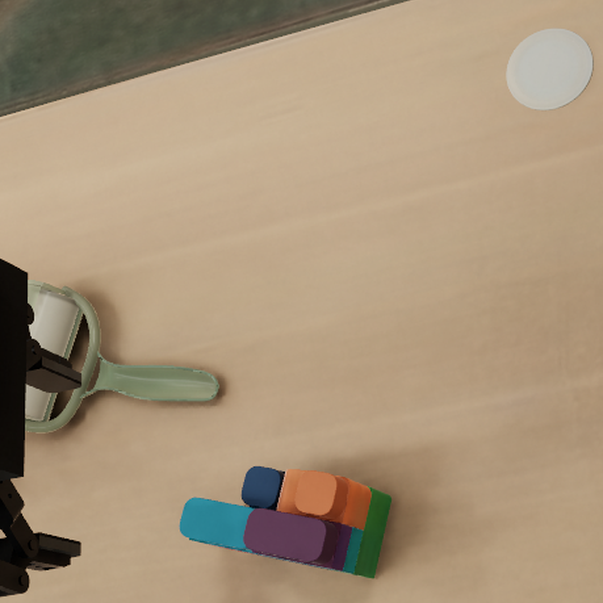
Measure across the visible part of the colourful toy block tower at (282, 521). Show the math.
Physical size ≈ 6.5 cm
Edges: (275, 559), (294, 469)
Apparent size = √((294 − 275)² + (559 − 469)²) = 92 px
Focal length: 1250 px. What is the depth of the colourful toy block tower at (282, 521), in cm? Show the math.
Distance = focal length × physical size ÷ apparent size = 1250 × 6.5 ÷ 92 = 88.3 cm
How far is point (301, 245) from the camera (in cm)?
102.0
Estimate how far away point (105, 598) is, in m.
0.98
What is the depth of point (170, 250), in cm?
105.6
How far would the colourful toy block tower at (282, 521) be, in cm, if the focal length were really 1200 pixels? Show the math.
Distance = focal length × physical size ÷ apparent size = 1200 × 6.5 ÷ 92 = 84.8 cm
